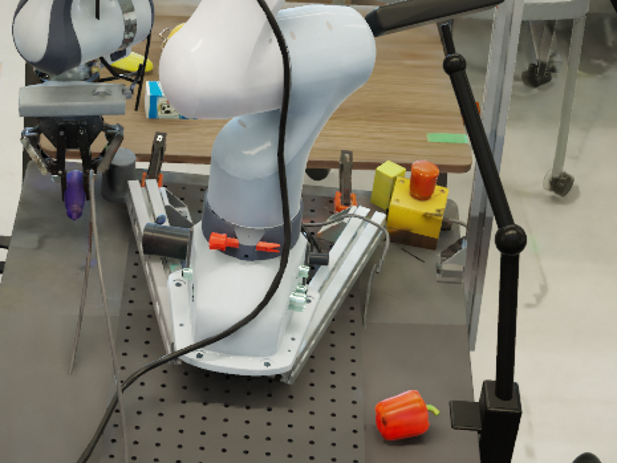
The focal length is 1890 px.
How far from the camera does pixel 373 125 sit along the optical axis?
2.820 meters

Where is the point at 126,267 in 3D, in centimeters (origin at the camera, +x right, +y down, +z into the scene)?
(-23.4, 4.6, 243.1)

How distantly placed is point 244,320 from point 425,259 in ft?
1.373

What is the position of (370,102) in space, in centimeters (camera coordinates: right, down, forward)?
(9.4, -19.5, 286.9)

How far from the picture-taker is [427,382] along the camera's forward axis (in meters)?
2.329

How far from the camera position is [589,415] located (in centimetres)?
339.6

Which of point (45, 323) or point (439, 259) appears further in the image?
point (439, 259)

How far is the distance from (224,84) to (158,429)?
42.2cm

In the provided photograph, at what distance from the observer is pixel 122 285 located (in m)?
2.417

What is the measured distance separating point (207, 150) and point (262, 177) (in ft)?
1.887

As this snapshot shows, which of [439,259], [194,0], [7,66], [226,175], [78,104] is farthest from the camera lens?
[7,66]

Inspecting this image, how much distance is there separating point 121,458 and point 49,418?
115 mm

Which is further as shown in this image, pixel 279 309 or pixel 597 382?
pixel 597 382

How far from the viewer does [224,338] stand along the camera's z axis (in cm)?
220.4

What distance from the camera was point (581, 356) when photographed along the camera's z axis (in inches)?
138.92

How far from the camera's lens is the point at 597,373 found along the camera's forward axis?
3.493m

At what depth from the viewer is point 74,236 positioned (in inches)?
97.98
